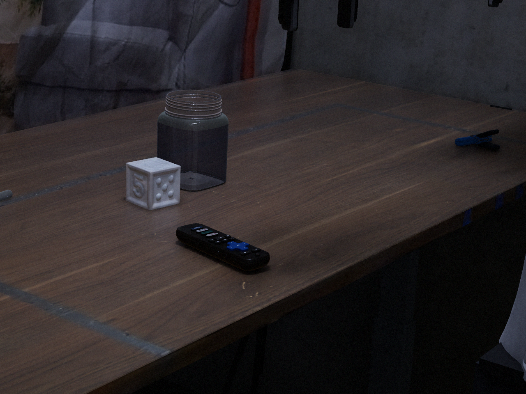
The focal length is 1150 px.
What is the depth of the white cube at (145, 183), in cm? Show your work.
Physical span: about 7.4 cm
Edge pixels: (125, 183), (180, 183)
Span in the image = 180 - 125 = 55 px
Depth = focal length * physical span / span in the image = 1150 * 7.4 / 55 = 154.7 cm
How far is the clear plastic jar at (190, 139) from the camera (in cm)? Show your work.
Physical span: about 10.0 cm
Edge pixels: (157, 139), (227, 141)
Span in the image = sqrt((227 - 157)^2 + (141 - 139)^2) = 70 px
Depth = focal length * physical span / span in the image = 1150 * 10.0 / 70 = 164.3 cm
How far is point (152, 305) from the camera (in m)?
1.24
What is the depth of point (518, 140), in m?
2.00
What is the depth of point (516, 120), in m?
2.15
